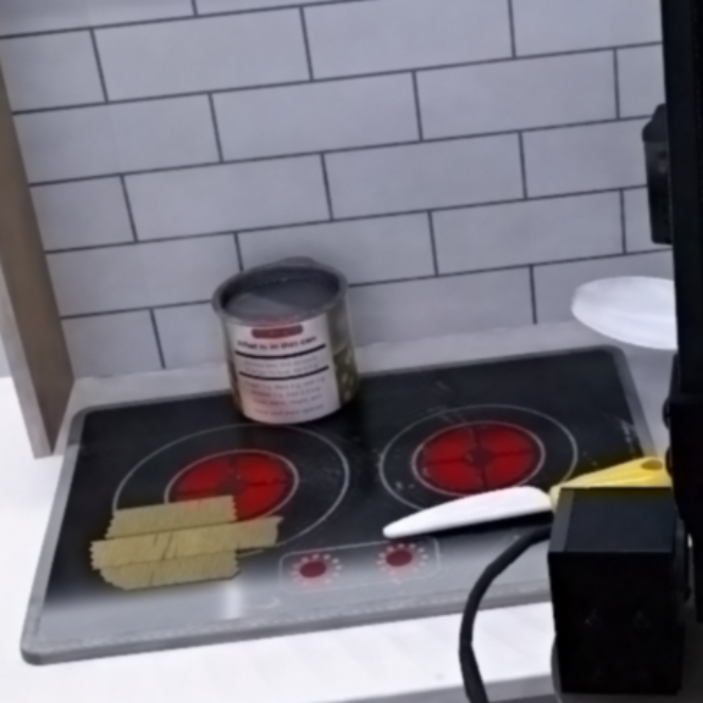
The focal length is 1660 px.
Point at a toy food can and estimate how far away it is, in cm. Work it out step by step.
Position in the image: (316, 376)
Endpoints: (224, 355), (351, 326)
Size in pixels = √((351 - 224)² + (355 - 326)²) = 130 px
True size ≈ 6.2 cm
Depth = focal length × true size / size in pixels = 1660 × 6.2 / 130 = 79.2 cm
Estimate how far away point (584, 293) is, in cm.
74.2
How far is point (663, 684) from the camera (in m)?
0.45
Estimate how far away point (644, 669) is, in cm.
44.3
